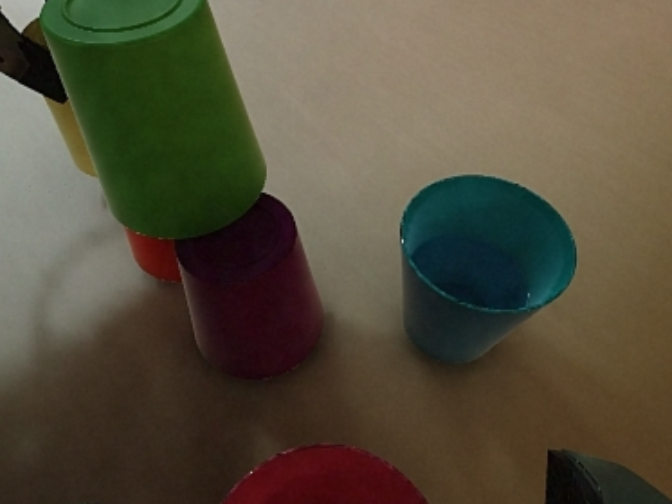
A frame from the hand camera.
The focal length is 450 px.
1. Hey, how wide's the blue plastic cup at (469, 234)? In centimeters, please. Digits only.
8.5
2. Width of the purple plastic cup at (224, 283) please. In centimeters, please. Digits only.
6.1
